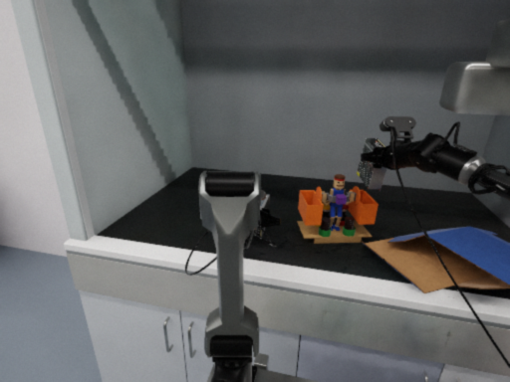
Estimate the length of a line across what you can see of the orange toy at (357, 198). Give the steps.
True span ≈ 8.7 cm
Edges: (348, 210), (364, 190)
Apparent span = √((364 − 348)² + (210 − 190)²) = 26 px
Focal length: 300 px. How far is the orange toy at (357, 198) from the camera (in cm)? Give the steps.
Depth = focal length × true span / apparent span = 300 × 8.7 / 26 = 100.4 cm
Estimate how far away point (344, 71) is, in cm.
129.0
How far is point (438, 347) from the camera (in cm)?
74.4
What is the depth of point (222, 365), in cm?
54.4
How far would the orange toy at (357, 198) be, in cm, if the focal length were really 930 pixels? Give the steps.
Depth = focal length × true span / apparent span = 930 × 8.7 / 26 = 311.2 cm
